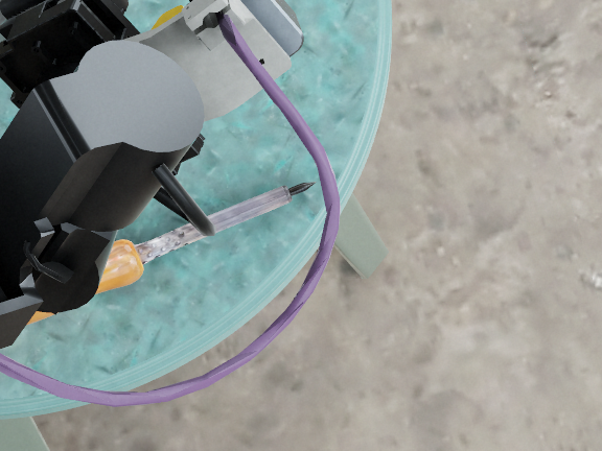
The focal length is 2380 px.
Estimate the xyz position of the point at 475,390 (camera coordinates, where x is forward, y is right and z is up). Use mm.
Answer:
(1680, 123, -117)

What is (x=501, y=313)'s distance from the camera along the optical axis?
1.694 meters

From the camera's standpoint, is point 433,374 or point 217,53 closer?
point 217,53

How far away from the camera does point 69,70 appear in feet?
3.506

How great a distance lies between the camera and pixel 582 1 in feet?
5.753

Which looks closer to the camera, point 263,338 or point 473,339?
point 263,338

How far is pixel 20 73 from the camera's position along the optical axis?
1089mm

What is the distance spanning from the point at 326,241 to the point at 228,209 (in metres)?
0.207

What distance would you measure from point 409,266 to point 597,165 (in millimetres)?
154

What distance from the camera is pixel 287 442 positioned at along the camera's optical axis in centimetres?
168.4

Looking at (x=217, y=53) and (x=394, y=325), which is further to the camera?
(x=394, y=325)

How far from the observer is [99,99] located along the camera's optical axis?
95.5 cm

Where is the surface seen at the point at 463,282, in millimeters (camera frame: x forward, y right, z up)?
(1703, 116, -41)

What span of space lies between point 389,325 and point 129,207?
73.2 centimetres

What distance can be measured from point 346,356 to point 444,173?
152mm

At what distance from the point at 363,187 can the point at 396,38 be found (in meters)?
0.118

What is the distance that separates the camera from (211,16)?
1032 mm

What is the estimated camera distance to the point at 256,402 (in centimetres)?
169.4

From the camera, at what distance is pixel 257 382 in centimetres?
169.8

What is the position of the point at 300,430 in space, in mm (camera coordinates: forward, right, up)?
(1685, 0, -145)

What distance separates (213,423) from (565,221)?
0.290 metres
